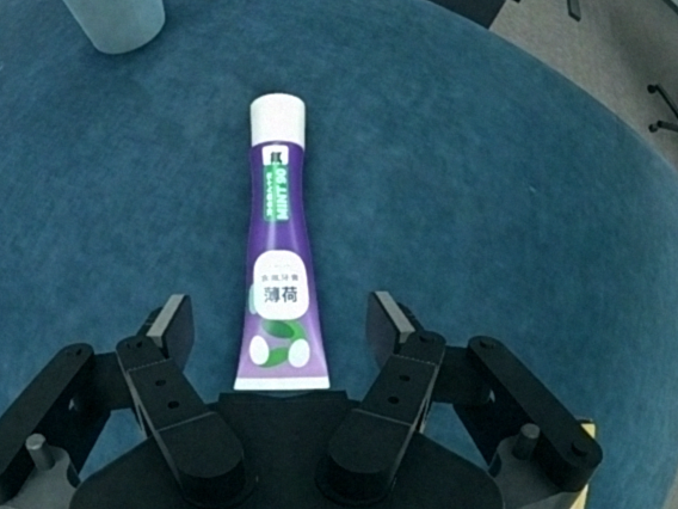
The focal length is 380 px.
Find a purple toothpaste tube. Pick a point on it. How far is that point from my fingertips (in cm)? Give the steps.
Where the fingertips would meet: at (279, 314), depth ≈ 15.3 cm
Purple toothpaste tube: at (275, 275), depth ≈ 19.5 cm
Ahead = object depth − fingertip depth = 19.5 − 15.3 = 4.2 cm
Right of the fingertips ≈ -0.3 cm
Down from the fingertips ≈ -1.5 cm
Distance = √(ahead² + right² + down²) = √(4.2² + (-0.3)² + (-1.5)²) = 4.5 cm
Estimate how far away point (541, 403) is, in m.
0.073
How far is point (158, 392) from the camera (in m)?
0.076
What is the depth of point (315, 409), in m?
0.081
